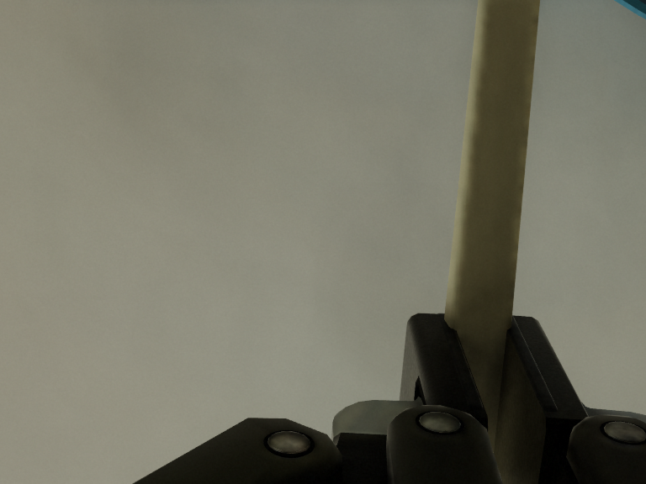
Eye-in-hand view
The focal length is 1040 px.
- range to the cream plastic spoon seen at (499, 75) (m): 0.151
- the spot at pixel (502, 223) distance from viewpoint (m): 0.155
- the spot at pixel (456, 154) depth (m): 0.245
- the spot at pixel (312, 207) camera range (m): 0.248
